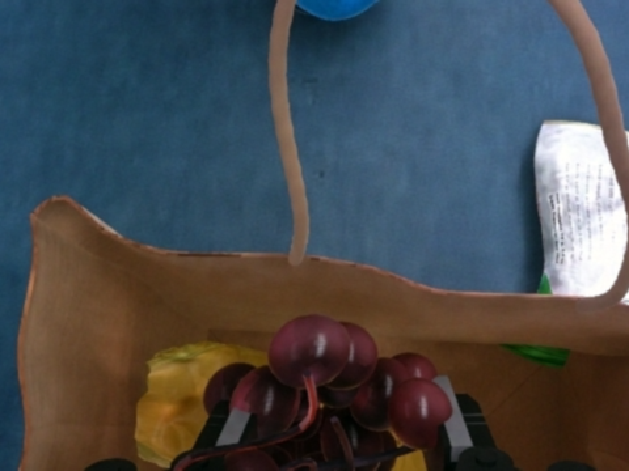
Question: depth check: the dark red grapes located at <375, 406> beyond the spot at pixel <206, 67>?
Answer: No.

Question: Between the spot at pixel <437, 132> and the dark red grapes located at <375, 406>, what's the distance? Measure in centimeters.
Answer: 30.1

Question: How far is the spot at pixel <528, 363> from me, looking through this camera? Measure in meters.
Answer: 0.434

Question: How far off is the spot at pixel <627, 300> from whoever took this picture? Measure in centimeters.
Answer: 39.4

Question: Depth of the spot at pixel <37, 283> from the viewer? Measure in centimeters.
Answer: 18.9

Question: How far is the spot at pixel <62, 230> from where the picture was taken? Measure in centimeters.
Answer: 20.8

